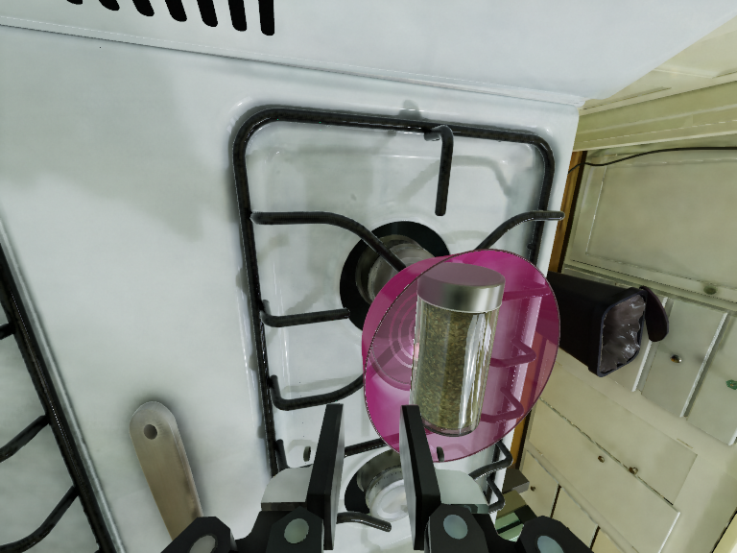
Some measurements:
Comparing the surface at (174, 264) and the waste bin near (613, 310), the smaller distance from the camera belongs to the surface at (174, 264).
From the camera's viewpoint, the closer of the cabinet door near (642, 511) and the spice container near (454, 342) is the spice container.
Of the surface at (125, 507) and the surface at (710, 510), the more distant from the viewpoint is the surface at (710, 510).
